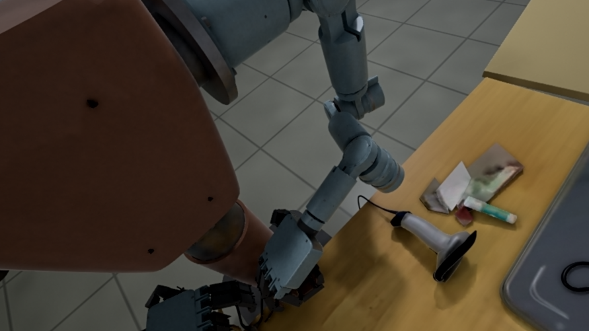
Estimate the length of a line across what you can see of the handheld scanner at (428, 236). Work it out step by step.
Real size ~ 15.3 cm
Endpoints: (396, 214), (461, 259)
Apparent size = sqrt((461 - 396)**2 + (259 - 214)**2) = 79 px
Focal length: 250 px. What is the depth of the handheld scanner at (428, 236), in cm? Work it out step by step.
Distance from the camera = focal length * real size / apparent size = 250 * 15.3 / 79 = 48.4 cm
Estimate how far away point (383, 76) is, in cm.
199.0
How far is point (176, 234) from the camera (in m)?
0.353
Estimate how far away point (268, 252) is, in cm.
46.3
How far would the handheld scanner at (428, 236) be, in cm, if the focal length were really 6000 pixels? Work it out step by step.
Distance from the camera = focal length * real size / apparent size = 6000 * 15.3 / 79 = 1162.0 cm
